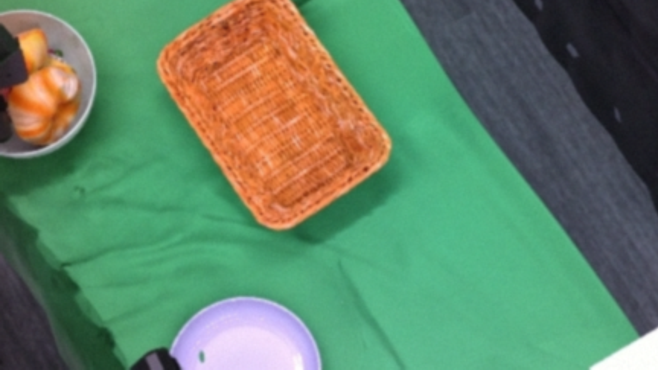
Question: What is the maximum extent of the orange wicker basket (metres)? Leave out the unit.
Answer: 0.30

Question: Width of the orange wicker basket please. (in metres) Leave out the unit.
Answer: 0.20

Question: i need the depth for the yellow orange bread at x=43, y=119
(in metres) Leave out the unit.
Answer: 2.85

